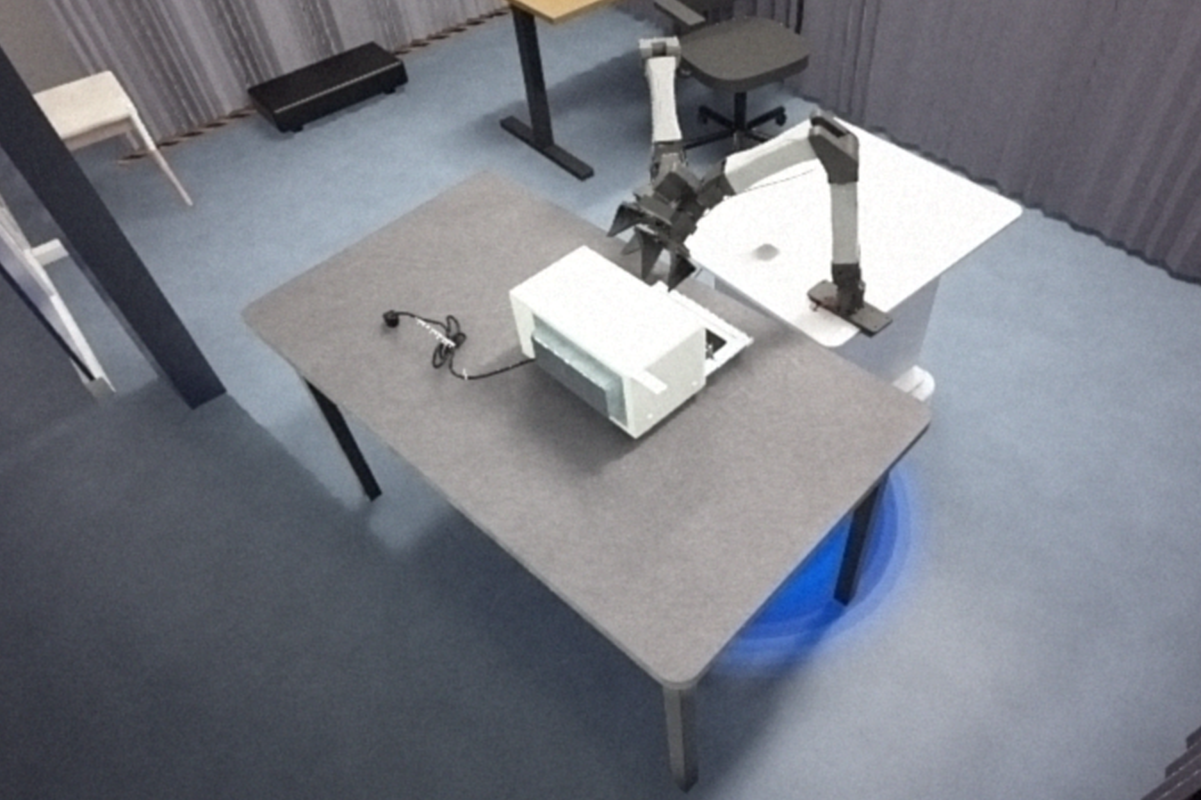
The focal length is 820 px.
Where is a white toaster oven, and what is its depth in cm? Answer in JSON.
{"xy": [626, 376], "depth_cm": 150.6}
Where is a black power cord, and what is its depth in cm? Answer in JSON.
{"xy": [392, 316], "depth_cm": 188.0}
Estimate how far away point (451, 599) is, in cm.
232.1
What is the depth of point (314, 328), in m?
1.933
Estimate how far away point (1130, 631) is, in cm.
215.5
